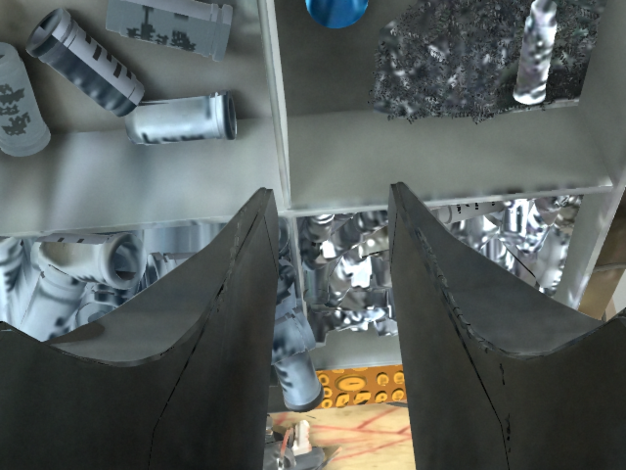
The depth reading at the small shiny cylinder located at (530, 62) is 192mm.
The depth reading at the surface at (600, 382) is 39mm.
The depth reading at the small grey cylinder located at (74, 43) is 185mm.
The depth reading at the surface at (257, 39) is 200mm.
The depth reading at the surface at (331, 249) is 228mm.
